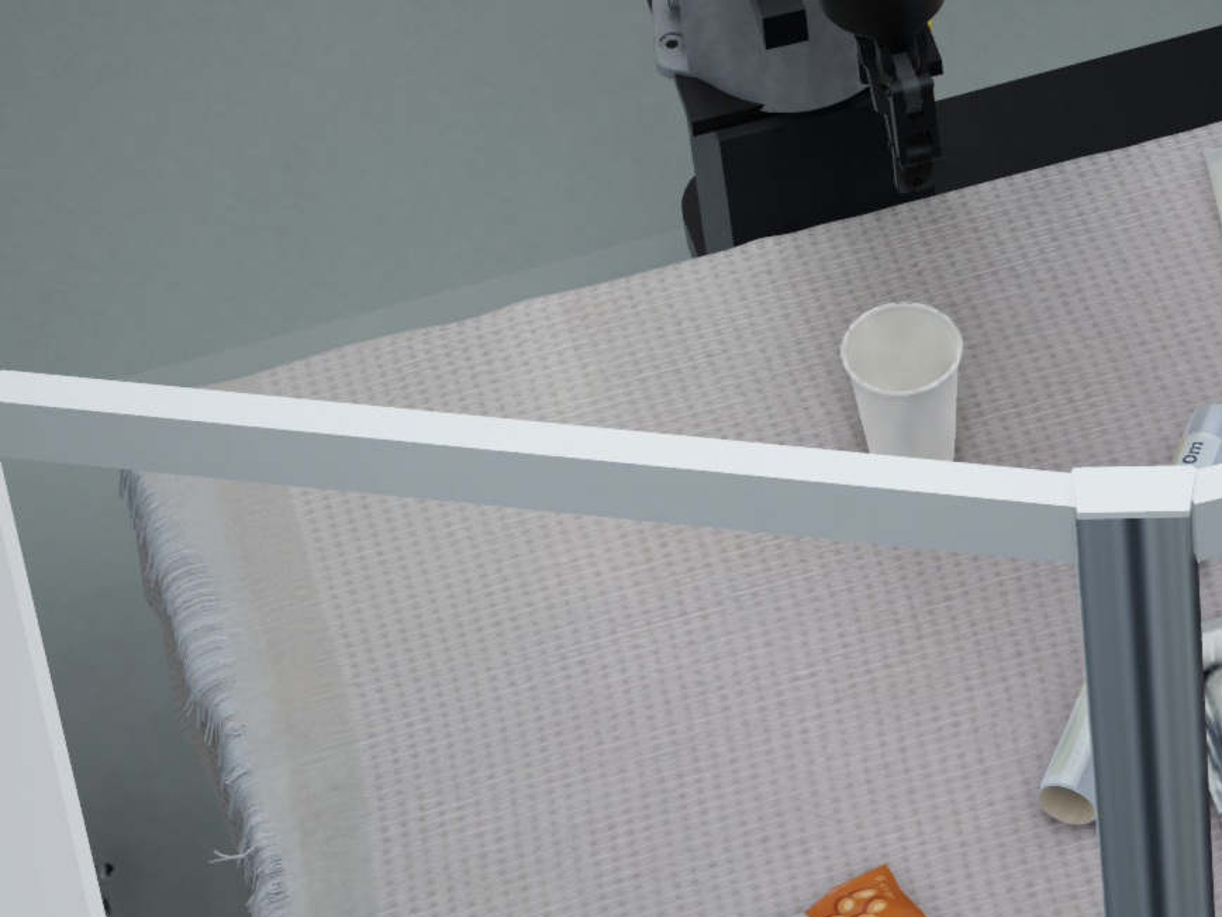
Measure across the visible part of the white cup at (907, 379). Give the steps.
Real span ≈ 6.8 cm
Edge pixels: (849, 375), (957, 384)
Span in pixels = √((957 - 849)² + (384 - 375)²) = 108 px
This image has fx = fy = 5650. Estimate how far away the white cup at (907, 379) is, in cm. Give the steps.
Depth = focal length × real span / span in pixels = 5650 × 6.8 / 108 = 355.7 cm
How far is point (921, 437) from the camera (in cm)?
346.1
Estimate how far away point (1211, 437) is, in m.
3.46
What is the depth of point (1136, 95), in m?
4.45
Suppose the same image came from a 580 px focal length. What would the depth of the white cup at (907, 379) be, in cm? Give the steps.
Depth = focal length × real span / span in pixels = 580 × 6.8 / 108 = 36.5 cm
